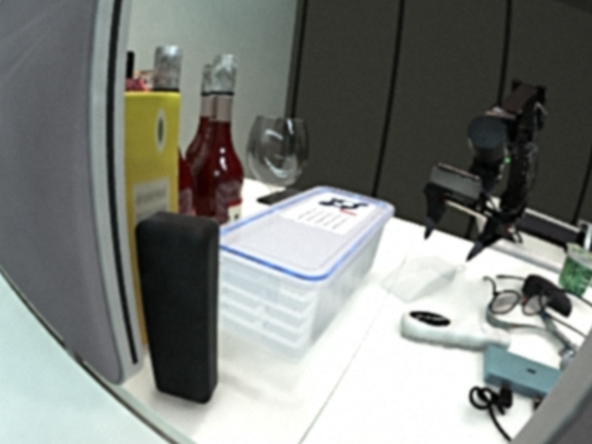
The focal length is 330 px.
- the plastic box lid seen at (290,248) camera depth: 12.0 in
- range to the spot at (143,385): 9.7 in
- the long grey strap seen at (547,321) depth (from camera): 16.3 in
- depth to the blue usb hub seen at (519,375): 11.3 in
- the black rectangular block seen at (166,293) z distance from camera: 7.9 in
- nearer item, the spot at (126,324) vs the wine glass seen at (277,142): the spot at (126,324)
